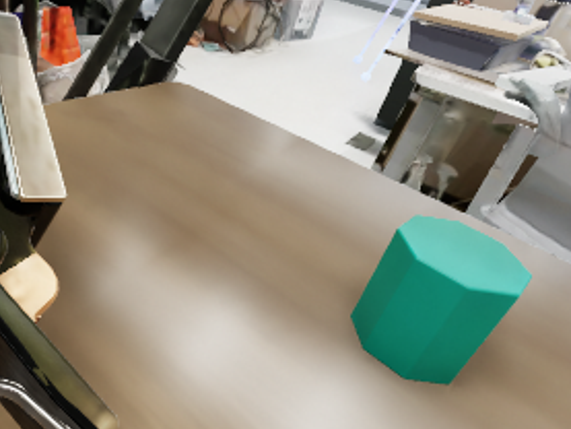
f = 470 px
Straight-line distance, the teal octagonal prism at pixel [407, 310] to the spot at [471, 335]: 2 centimetres.
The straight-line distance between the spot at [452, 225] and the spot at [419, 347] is 4 centimetres.
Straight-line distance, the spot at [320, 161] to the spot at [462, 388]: 16 centimetres.
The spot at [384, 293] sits 16 centimetres from the camera.
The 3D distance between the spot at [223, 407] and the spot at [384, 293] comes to 6 centimetres.
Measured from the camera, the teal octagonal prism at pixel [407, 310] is 16 centimetres away.
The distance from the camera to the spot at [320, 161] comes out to 29 centimetres.
